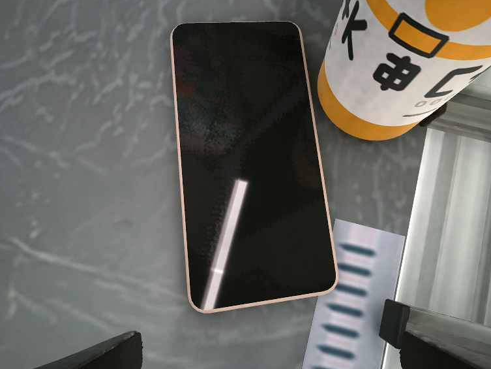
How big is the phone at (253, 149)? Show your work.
True span ≈ 15.8 cm
Endpoints: (244, 21), (264, 304)
Apparent span = sqrt((264 - 244)^2 + (304 - 21)^2) = 284 px
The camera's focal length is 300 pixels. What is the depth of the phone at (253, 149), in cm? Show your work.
Distance = focal length * true span / apparent span = 300 * 15.8 / 284 = 16.7 cm
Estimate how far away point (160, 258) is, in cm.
16.3
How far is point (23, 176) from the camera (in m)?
0.17
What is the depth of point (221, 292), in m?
0.15
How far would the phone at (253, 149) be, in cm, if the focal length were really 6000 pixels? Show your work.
Distance = focal length * true span / apparent span = 6000 * 15.8 / 284 = 333.8 cm
